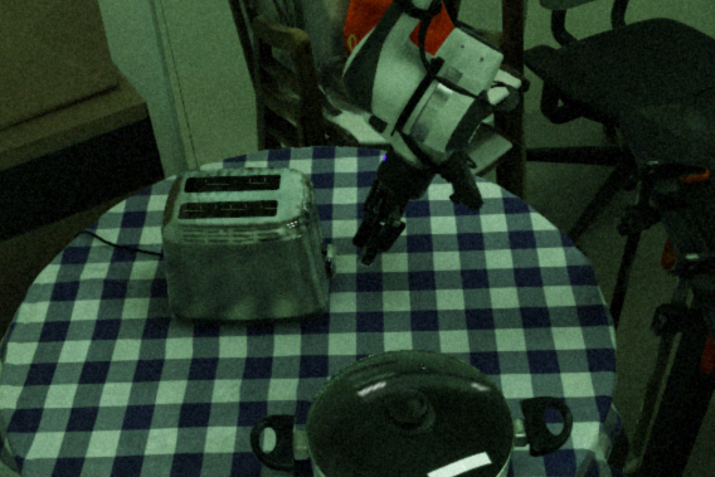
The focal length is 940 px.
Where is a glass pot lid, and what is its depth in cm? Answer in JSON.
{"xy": [423, 424], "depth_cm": 108.5}
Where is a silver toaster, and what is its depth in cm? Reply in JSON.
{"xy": [278, 256], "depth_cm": 129.6}
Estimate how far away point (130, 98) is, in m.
1.82
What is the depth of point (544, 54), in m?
2.28
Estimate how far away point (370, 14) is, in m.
2.10
